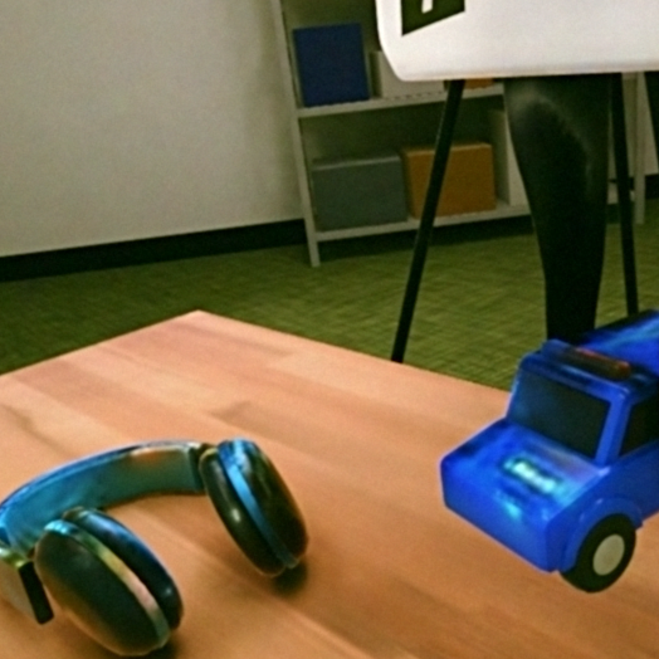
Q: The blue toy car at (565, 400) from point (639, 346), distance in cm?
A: 3.0
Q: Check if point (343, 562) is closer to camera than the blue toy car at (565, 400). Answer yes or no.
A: No
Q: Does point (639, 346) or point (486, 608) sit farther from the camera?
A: point (486, 608)
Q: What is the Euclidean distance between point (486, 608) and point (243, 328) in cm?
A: 46.2
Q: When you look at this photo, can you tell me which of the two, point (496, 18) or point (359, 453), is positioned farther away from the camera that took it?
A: point (359, 453)
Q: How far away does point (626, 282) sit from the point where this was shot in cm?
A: 143.9
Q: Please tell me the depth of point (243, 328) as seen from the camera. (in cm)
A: 75.1
